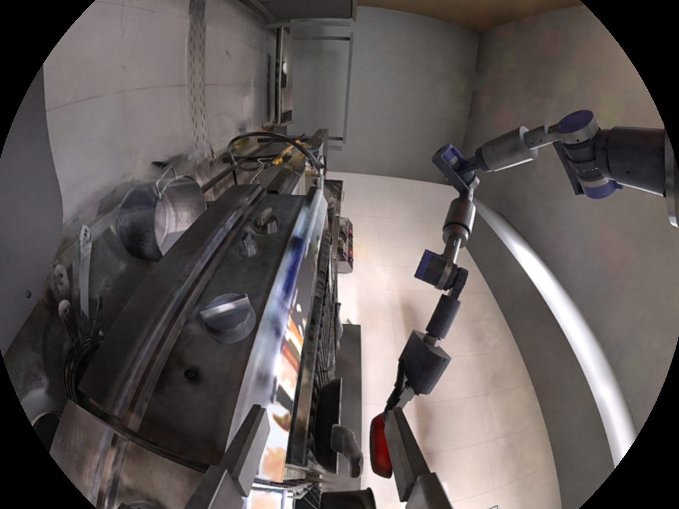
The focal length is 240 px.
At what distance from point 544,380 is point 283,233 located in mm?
1428

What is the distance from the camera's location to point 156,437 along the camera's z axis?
5.86 inches

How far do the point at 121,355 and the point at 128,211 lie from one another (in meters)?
0.515

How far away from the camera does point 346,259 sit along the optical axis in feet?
5.119

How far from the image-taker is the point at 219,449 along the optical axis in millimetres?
161

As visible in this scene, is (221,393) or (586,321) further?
(586,321)

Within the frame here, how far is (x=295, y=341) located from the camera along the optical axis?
0.286 metres

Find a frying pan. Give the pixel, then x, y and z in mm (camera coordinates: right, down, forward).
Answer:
(327,445), at (-17, 271, 267)

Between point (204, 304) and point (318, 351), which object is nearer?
point (204, 304)

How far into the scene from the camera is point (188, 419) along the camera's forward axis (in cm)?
17.7

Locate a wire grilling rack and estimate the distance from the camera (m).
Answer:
(333, 289), 0.562 m

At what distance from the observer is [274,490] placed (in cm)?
14.3

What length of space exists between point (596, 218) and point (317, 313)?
189.6cm

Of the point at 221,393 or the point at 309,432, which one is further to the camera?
the point at 309,432

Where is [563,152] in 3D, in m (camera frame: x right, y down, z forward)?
(0.454, -0.205, 0.309)

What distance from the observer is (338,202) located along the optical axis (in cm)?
148.5

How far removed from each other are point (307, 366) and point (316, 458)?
0.158 metres

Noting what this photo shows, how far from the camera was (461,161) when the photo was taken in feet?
1.876

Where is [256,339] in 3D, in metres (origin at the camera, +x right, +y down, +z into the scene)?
(-0.092, 0.095, 0.247)
